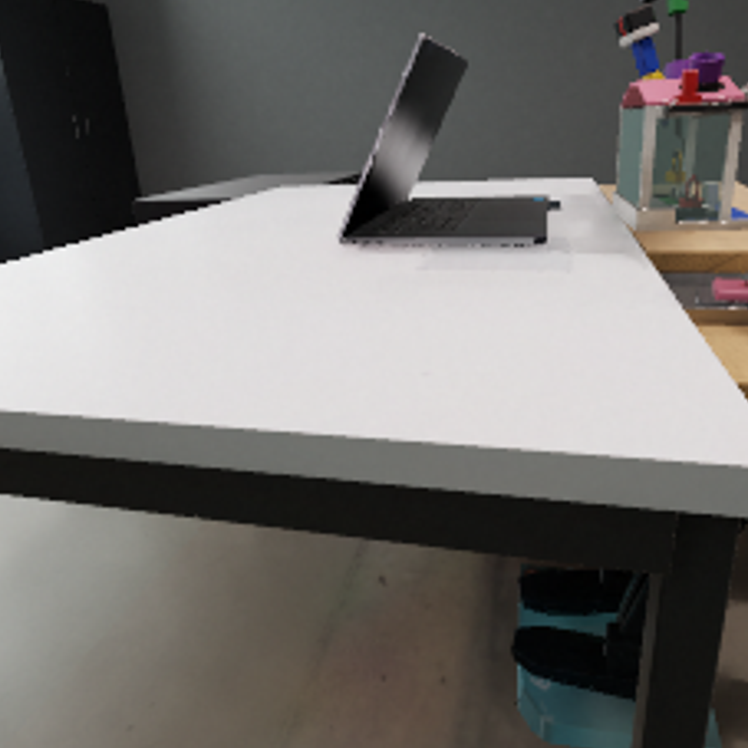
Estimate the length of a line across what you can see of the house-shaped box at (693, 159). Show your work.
Actual span ≈ 17.1 cm
Edges: (688, 230), (699, 82)
Span in pixels = sqrt((699 - 688)^2 + (230 - 82)^2) = 148 px
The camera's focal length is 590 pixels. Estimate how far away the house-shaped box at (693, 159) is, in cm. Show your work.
Distance = focal length * actual span / span in pixels = 590 * 17.1 / 148 = 68.2 cm
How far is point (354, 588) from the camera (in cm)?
119.3
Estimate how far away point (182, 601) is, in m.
1.18
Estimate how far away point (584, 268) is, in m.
0.58
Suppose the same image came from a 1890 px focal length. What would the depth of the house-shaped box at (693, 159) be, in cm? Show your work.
Distance = focal length * actual span / span in pixels = 1890 * 17.1 / 148 = 218.4 cm
